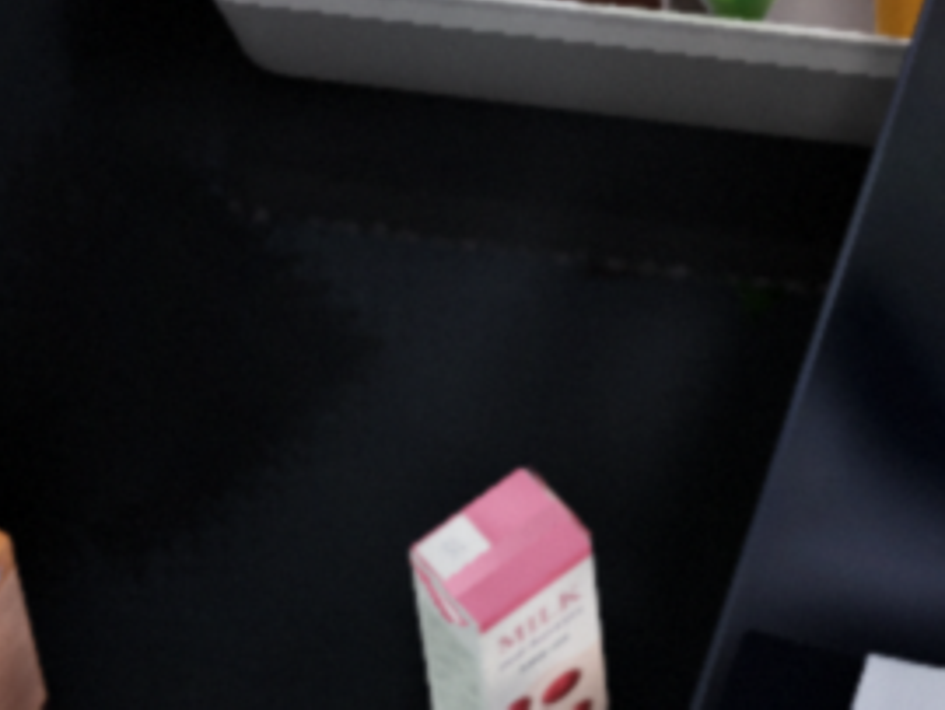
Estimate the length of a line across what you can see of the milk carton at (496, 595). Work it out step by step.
Real size ≈ 5.7 cm
Endpoints: (417, 604), (594, 585)
Size in pixels = √((594 - 417)² + (604 - 585)²) = 178 px
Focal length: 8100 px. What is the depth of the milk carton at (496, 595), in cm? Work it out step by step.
Distance from the camera = focal length × real size / size in pixels = 8100 × 5.7 / 178 = 259.4 cm
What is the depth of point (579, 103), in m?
2.77
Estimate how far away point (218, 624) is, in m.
2.67
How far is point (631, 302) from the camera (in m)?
2.74
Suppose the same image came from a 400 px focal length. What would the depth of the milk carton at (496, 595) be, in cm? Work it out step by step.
Distance from the camera = focal length × real size / size in pixels = 400 × 5.7 / 178 = 12.8 cm
